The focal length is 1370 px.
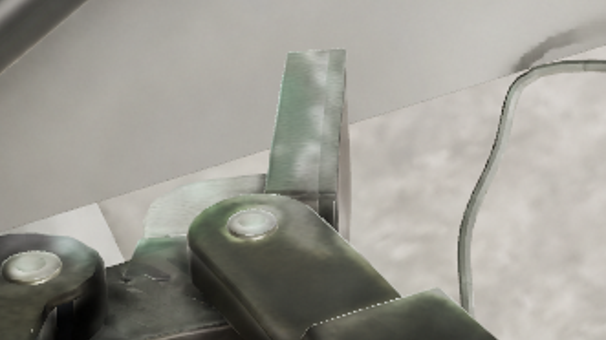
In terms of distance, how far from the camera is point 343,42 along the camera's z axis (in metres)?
0.475

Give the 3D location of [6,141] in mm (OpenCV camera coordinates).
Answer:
(-101, -10, 475)

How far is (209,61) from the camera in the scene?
1.550ft

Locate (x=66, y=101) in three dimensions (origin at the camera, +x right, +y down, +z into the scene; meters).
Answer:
(-0.080, -0.023, 0.472)

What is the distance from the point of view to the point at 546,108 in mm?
1408

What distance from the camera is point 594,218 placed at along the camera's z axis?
145.6 centimetres

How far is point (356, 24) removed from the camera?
1.552 ft

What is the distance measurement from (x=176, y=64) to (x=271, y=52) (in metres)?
0.033

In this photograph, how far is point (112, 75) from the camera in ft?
1.545

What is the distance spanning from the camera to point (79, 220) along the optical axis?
49.53 inches

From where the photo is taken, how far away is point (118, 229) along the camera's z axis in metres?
1.398

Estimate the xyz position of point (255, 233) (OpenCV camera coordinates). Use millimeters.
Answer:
(-4, 5, 118)

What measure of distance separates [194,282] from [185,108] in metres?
0.360

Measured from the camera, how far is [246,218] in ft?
0.396

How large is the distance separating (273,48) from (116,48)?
0.053m
